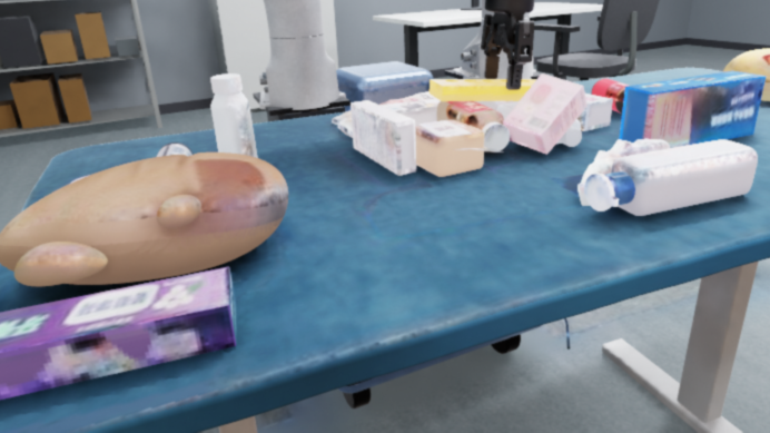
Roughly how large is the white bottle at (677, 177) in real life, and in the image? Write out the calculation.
True size ≈ 19.4 cm
Endpoints: (585, 194), (756, 164)
Size in pixels = √((756 − 585)² + (194 − 164)²) = 174 px
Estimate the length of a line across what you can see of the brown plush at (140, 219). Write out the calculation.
True size ≈ 11.2 cm
Endpoints: (131, 162), (150, 279)
Size in pixels = √((150 − 131)² + (279 − 162)²) = 119 px
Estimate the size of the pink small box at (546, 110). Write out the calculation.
True size ≈ 11.2 cm
Endpoints: (519, 144), (570, 82)
Size in pixels = √((570 − 519)² + (144 − 82)²) = 80 px
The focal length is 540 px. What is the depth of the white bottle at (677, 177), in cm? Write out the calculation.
Distance = focal length × true size ÷ size in pixels = 540 × 19.4 ÷ 174 = 60.2 cm
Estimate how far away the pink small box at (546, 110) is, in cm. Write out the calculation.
Distance = focal length × true size ÷ size in pixels = 540 × 11.2 ÷ 80 = 75.6 cm
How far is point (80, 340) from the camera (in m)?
0.368
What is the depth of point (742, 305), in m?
1.116
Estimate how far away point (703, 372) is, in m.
1.199
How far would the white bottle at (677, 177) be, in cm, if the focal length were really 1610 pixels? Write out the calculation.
Distance = focal length × true size ÷ size in pixels = 1610 × 19.4 ÷ 174 = 179.5 cm
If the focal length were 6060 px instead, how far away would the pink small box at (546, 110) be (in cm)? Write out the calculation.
Distance = focal length × true size ÷ size in pixels = 6060 × 11.2 ÷ 80 = 848.4 cm
